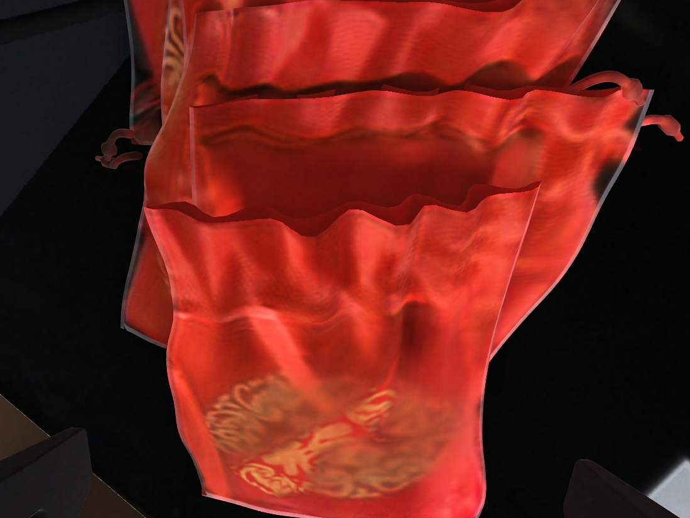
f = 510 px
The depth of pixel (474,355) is 0.146 m.
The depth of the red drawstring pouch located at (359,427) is 0.155 m.
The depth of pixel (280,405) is 0.153 m.
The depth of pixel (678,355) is 0.173 m.
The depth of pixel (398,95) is 0.112 m.
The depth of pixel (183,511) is 0.199 m.
